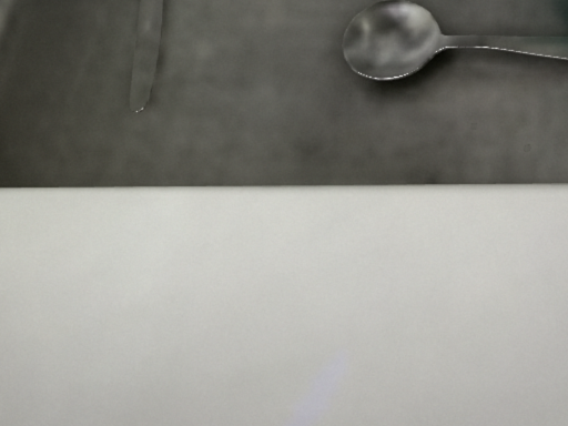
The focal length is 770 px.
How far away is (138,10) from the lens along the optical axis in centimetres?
49.3

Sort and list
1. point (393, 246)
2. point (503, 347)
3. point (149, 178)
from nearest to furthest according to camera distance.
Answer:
point (503, 347), point (393, 246), point (149, 178)

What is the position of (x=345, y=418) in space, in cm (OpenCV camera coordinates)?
(1.5, 4.9, 18.3)

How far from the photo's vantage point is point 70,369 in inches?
8.94

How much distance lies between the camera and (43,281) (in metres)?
0.246

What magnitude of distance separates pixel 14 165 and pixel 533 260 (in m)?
0.388

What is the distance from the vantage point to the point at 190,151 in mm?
426

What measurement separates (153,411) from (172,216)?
57 millimetres

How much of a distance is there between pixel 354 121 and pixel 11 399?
0.716ft

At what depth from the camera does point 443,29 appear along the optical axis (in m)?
0.383

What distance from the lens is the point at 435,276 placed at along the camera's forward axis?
0.185 meters

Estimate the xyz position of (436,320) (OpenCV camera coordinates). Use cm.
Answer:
(3.6, 2.5, 18.1)

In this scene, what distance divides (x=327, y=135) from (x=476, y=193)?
206 millimetres

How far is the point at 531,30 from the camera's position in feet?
1.182

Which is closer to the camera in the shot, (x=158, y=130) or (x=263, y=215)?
(x=263, y=215)

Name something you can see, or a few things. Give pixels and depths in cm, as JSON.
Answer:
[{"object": "silver spoon", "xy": [387, 57], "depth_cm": 38.6}, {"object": "thin metal utensil", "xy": [141, 70], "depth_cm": 46.6}]

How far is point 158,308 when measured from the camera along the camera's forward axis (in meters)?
0.220

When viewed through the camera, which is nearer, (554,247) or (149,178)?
(554,247)
